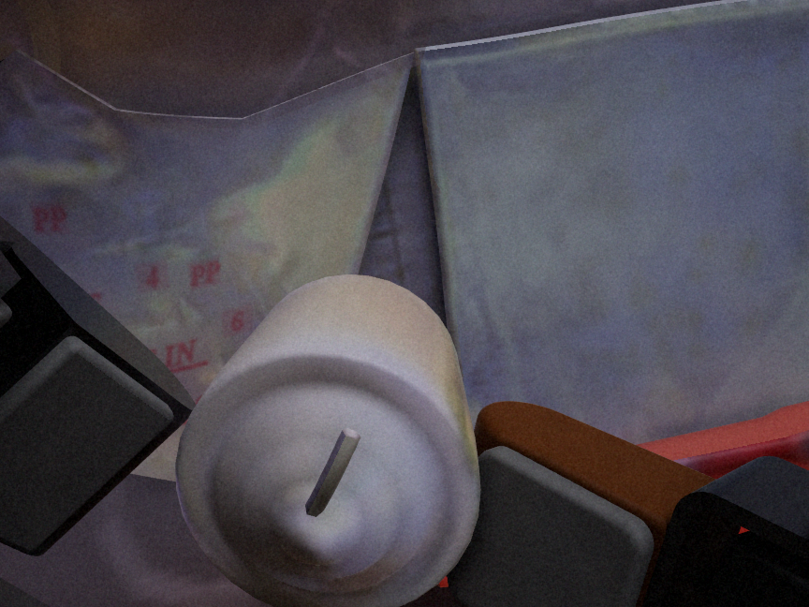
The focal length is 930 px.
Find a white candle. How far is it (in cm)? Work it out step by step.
Pixel: (365, 524)
Edges: (176, 484), (470, 419)
Size in pixels = √((470 - 176)² + (484 - 419)²) = 301 px
Actual size ≈ 3.8 cm
Depth = focal length × actual size / size in pixels = 930 × 3.8 / 301 = 11.7 cm
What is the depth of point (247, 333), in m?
0.249
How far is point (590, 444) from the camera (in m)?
0.122
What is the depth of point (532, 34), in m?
0.235
